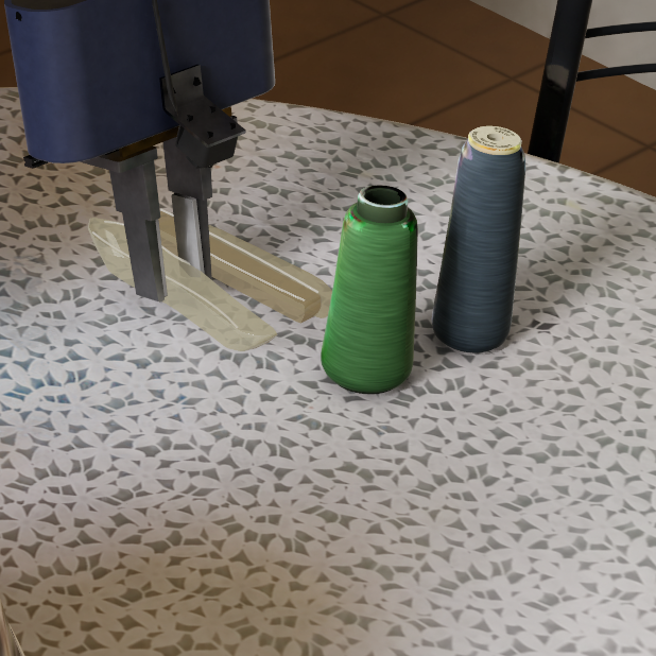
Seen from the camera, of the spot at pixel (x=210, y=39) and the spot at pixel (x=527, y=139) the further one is the spot at pixel (x=527, y=139).
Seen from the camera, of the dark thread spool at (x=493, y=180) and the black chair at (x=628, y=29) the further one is the black chair.
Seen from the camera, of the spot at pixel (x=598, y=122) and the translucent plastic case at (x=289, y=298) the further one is the spot at pixel (x=598, y=122).
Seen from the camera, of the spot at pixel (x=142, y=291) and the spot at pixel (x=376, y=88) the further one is the spot at pixel (x=376, y=88).
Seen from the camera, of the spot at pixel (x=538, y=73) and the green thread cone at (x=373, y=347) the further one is the spot at pixel (x=538, y=73).
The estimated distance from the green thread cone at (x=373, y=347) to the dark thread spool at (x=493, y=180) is 11 cm.
